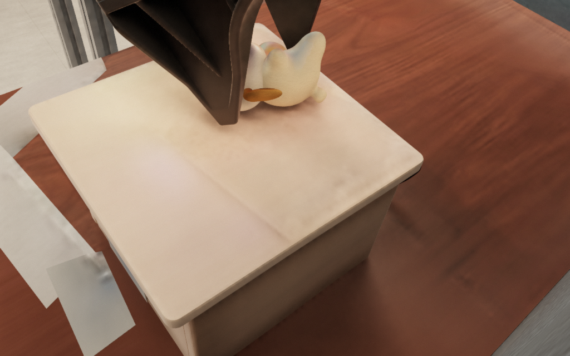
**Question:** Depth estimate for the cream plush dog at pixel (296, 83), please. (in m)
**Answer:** About 0.259 m

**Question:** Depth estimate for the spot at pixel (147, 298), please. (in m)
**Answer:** About 0.305 m

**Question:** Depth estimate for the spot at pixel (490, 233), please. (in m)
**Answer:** About 0.363 m

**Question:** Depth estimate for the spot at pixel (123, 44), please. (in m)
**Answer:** About 1.662 m

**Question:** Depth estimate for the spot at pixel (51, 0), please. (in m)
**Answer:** About 0.774 m

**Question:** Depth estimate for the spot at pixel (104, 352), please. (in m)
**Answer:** About 0.286 m

